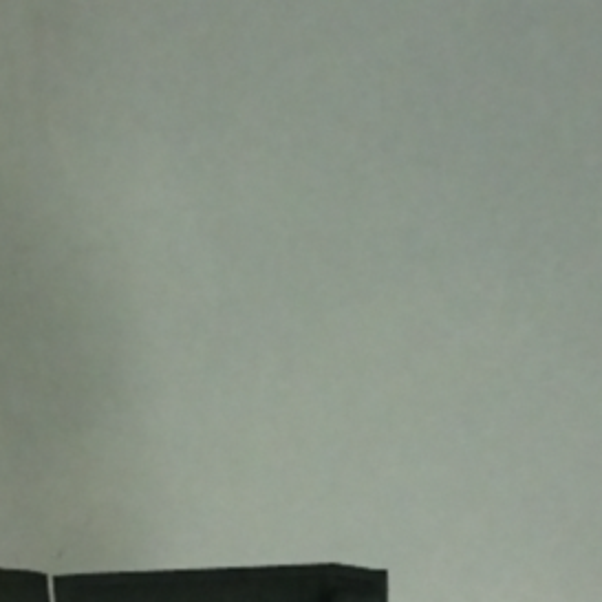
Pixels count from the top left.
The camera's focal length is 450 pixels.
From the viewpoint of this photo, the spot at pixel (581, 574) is 33.1 cm away.
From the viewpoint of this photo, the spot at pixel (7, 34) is 36.0 cm away.
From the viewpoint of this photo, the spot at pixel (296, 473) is 36.7 cm away.
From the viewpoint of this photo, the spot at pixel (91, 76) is 35.1 cm away.
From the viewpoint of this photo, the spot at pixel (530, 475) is 32.7 cm away.
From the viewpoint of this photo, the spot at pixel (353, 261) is 33.1 cm away.
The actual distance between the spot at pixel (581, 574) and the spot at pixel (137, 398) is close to 38.1 cm.
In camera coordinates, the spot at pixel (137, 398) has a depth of 38.6 cm.
